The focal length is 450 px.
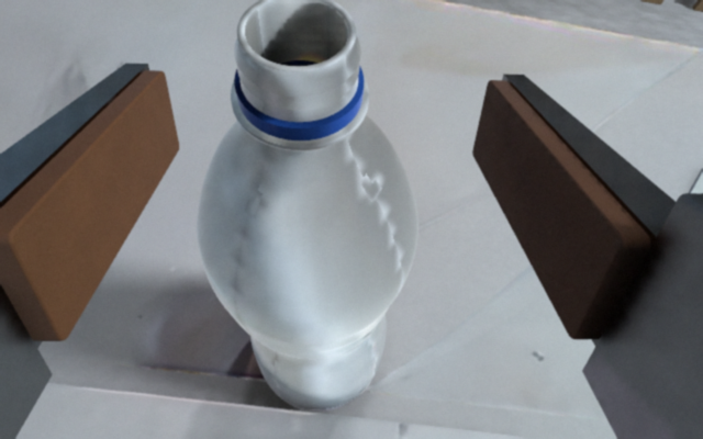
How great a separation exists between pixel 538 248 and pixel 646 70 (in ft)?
1.848

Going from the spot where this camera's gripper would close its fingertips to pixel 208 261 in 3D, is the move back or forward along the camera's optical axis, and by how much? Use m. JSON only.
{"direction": "forward", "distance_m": 0.063}

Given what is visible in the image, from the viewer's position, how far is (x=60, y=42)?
0.473 metres

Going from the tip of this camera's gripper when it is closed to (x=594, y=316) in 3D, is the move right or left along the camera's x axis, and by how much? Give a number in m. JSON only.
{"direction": "right", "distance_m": 0.031}

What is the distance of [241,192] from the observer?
0.121m

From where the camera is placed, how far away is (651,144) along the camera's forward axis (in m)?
0.451

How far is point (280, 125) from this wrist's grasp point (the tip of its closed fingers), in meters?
0.020

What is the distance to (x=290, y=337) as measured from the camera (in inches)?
6.07

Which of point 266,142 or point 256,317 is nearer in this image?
point 266,142

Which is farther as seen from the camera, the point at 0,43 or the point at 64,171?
the point at 0,43

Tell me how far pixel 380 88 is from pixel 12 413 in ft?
1.490

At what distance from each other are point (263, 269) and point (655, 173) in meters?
0.443

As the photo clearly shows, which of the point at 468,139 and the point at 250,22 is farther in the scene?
the point at 468,139

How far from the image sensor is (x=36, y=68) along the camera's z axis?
0.453 metres

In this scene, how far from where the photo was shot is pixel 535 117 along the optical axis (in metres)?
0.066

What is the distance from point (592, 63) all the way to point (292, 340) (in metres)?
0.501

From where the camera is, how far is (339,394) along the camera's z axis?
261mm

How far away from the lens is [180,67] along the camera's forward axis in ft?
1.526

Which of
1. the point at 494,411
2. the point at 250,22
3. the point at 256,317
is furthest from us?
the point at 494,411

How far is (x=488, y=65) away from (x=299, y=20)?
438 millimetres

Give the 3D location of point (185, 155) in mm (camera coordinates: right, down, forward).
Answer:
(-152, -59, 413)

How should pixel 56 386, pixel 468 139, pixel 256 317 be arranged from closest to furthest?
1. pixel 256 317
2. pixel 56 386
3. pixel 468 139

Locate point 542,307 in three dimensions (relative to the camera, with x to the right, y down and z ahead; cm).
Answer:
(15.2, 7.1, 36.1)

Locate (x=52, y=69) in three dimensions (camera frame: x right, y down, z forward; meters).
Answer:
(-0.301, -0.151, 0.454)

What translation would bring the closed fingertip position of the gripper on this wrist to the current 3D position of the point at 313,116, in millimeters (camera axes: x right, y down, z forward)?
(-4, -3, 16)

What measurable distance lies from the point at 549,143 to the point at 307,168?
0.211 ft

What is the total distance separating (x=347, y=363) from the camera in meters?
0.230
